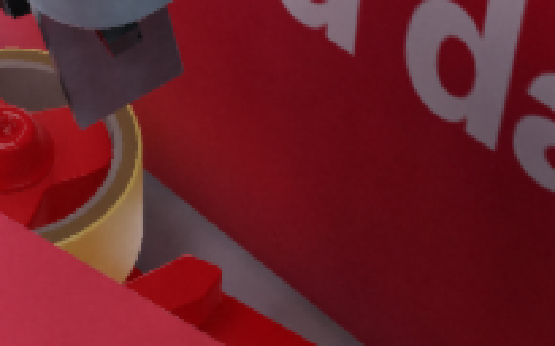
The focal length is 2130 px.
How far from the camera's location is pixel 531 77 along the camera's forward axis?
55.7 cm

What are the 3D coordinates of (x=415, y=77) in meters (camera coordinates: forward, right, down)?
(0.596, 0.038, -0.027)

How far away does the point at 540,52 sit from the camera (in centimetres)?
54.8

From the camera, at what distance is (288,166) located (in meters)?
0.678

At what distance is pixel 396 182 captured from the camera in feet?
2.086

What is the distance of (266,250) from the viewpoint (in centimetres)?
72.3

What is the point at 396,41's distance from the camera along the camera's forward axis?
592mm

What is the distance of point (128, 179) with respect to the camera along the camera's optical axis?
69.0 centimetres

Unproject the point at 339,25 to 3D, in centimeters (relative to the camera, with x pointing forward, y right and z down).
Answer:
(60.8, 1.8, -4.2)

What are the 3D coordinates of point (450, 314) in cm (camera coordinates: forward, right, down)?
(65.9, 5.3, 4.3)

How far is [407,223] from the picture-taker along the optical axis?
2.117 feet

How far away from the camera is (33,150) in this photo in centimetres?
68.9
